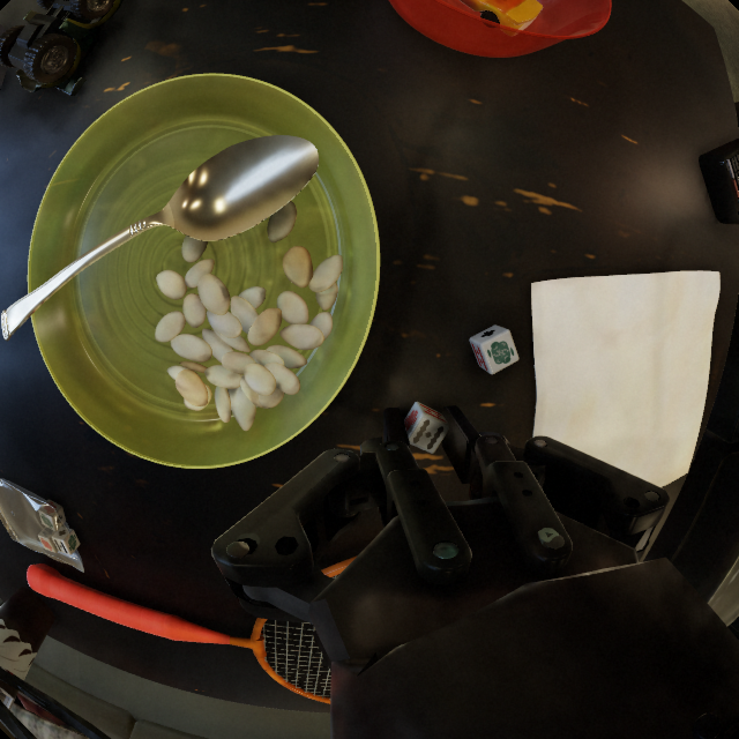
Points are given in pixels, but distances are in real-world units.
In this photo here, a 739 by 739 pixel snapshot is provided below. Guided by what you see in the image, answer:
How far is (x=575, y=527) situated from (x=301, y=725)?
130.0 cm

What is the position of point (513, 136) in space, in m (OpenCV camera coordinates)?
(0.071, -0.115, 0.139)

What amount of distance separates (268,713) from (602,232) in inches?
55.47

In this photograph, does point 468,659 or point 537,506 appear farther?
point 537,506

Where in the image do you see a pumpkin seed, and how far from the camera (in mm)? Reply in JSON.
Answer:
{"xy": [194, 344], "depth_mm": 153}

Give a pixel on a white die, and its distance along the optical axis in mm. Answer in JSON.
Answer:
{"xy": [422, 426], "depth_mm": 153}

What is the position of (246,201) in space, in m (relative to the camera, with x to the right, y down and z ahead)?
(-0.053, -0.072, 0.135)

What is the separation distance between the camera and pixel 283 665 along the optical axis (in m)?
0.24

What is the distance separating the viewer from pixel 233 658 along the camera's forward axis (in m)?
0.24

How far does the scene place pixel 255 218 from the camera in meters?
0.13

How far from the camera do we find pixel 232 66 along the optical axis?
12.1 centimetres

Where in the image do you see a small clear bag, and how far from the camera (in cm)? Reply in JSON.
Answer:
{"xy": [51, 531], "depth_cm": 16.8}

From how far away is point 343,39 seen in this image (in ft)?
0.40

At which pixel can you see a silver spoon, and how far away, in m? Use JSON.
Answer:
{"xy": [243, 195], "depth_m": 0.135}

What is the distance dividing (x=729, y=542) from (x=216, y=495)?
28.88 inches

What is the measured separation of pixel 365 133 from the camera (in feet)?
0.45

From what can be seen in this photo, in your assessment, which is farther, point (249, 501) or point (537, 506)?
point (249, 501)

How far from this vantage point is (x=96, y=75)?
0.360ft

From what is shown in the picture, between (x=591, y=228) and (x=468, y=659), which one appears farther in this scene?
(x=591, y=228)

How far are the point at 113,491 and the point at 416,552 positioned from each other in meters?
0.21

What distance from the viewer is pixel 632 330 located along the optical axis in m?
0.17
